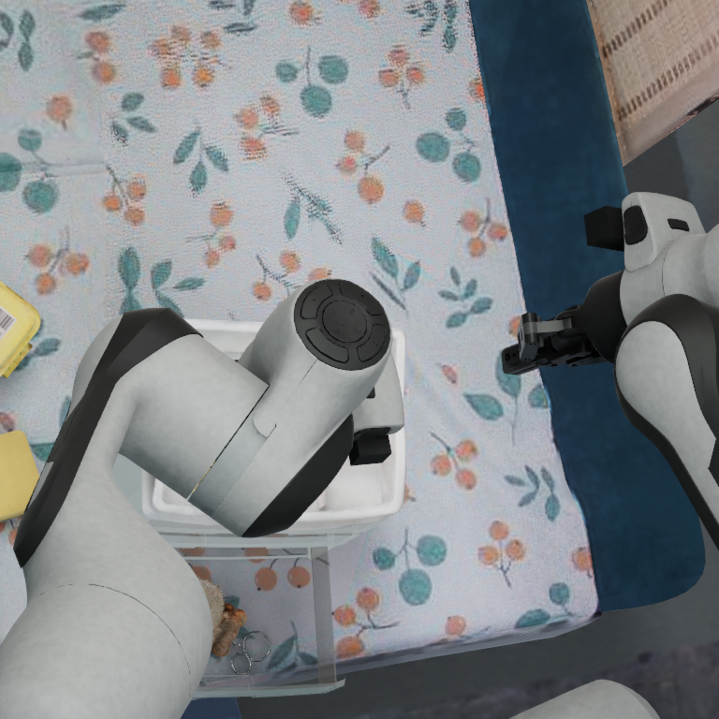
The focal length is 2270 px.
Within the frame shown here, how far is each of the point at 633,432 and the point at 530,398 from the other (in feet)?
0.377

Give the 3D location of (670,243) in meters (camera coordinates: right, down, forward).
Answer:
(0.237, -0.088, 1.730)

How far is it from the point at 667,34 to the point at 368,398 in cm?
80.3

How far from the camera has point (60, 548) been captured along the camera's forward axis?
1.336m

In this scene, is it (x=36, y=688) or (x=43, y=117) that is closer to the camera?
(x=36, y=688)

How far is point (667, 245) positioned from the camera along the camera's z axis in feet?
5.680

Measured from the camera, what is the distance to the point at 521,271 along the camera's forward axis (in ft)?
7.442

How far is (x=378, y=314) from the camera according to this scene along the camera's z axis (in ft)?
4.990

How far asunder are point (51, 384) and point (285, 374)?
0.611 meters

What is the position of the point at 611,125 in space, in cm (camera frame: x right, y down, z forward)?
(26.1, -24.2, 235.2)

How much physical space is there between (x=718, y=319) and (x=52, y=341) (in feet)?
2.366

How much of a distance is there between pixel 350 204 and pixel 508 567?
38.5 cm

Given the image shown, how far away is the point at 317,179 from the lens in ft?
7.266

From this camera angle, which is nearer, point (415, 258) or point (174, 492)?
point (174, 492)

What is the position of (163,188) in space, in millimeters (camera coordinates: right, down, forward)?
(-186, -162, 2154)

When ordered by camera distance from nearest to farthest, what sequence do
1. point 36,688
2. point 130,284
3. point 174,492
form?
1. point 36,688
2. point 174,492
3. point 130,284

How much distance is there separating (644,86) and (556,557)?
514 millimetres

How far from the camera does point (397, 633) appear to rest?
6.945 feet

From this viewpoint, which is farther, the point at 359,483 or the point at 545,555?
the point at 545,555

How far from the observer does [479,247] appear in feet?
7.408

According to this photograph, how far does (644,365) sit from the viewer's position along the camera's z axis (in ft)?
5.208

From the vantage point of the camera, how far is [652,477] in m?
2.258

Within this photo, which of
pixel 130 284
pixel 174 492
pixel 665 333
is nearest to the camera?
pixel 665 333
